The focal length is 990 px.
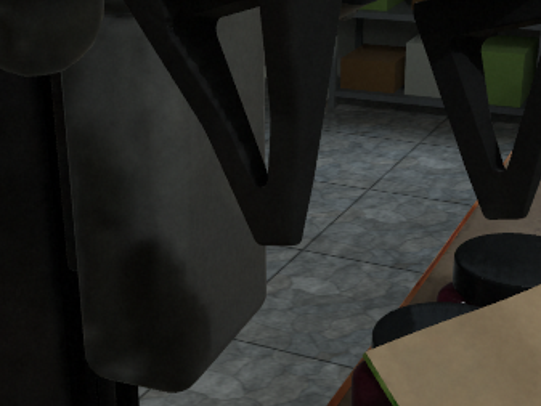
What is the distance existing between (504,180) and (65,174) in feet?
1.512

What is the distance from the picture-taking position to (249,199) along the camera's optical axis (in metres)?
0.247

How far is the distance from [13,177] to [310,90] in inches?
21.72

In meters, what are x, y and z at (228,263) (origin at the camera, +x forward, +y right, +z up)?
(0.745, -0.032, -0.046)

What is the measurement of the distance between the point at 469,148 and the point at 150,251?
39.1 centimetres

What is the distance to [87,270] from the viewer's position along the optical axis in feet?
2.296

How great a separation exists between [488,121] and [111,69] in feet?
1.204

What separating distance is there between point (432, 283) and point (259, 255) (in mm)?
142

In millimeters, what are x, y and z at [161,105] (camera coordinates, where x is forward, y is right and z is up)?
(633, -70, 63)

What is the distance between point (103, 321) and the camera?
0.710 metres

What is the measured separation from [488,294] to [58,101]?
1.049 ft

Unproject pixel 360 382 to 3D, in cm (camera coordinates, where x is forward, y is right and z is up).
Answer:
(54.4, 4.9, -9.9)

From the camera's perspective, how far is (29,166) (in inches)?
28.72

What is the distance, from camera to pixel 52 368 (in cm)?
79.2

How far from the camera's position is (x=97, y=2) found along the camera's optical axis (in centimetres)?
54.1

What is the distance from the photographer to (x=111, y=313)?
2.312 ft

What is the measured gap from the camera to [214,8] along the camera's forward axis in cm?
24.2

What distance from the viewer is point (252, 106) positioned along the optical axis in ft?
2.457
